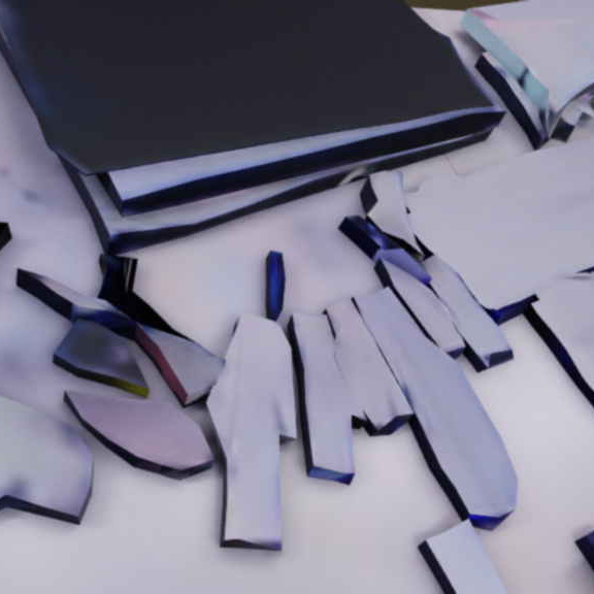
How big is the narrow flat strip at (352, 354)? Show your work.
Real span ≈ 17.9 cm
Edge pixels: (327, 307), (394, 431)
Span in pixels = √((394 − 327)² + (431 − 307)²) = 141 px
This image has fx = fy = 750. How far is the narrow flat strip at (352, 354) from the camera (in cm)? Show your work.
Depth = focal length × real span ÷ span in pixels = 750 × 17.9 ÷ 141 = 95.2 cm
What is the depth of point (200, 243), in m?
1.003
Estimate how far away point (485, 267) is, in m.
1.086
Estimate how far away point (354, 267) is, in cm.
105.2
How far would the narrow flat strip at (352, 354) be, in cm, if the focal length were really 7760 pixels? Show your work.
Depth = focal length × real span ÷ span in pixels = 7760 × 17.9 ÷ 141 = 985.1 cm
